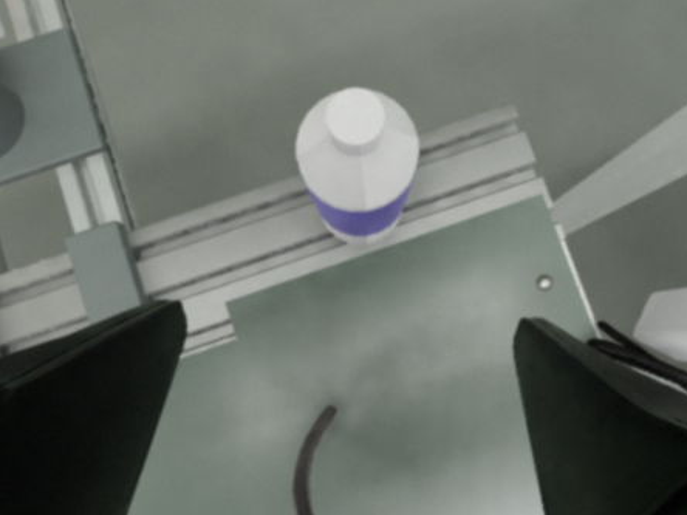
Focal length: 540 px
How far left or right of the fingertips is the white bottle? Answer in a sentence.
My estimate is 0.6 centimeters to the right.
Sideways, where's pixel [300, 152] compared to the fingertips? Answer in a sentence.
It's 2.2 centimeters to the left.
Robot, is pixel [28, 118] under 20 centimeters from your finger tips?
no
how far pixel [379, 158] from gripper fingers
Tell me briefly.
Looks like 8.0 centimeters.
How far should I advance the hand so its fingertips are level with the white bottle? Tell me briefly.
Close to 7.6 centimeters.
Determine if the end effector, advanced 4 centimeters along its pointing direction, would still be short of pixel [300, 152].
yes
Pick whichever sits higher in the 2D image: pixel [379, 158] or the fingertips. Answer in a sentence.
Pixel [379, 158] is higher in the 2D image.
